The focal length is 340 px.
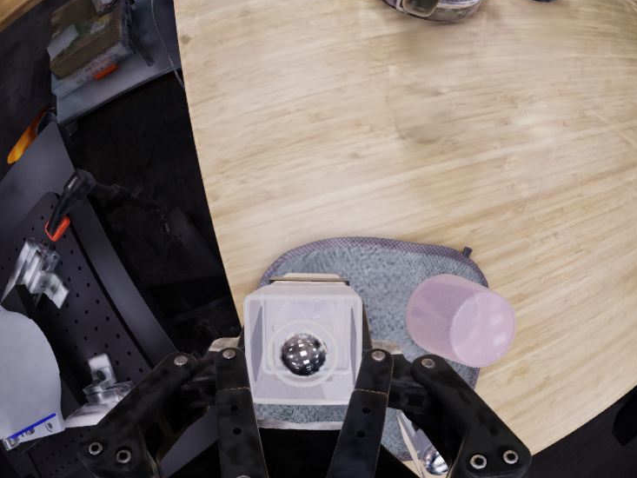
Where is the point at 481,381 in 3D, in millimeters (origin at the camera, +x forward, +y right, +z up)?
(293, 165, -144)

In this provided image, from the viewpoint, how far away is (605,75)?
312 mm

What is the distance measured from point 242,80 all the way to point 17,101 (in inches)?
65.61

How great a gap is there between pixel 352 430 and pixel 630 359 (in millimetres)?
465

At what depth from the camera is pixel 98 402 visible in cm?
30.5

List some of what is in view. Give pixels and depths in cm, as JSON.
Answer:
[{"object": "pink cup", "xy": [478, 312], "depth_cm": 21.1}, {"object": "clear rectangular container", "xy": [317, 352], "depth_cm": 11.3}]

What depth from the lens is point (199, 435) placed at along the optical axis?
1.169 feet

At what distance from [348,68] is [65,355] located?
19.71 inches

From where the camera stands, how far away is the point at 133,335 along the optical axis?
0.363 m

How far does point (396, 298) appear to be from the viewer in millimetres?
294

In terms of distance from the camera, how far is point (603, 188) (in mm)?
303

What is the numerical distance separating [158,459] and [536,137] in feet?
1.348

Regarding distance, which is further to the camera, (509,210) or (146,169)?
(146,169)

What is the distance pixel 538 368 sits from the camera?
293 mm

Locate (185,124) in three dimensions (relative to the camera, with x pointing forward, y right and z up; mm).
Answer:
(1065, -460, 396)

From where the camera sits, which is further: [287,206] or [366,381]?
[287,206]

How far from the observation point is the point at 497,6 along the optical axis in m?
0.316

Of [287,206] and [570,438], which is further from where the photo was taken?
[570,438]
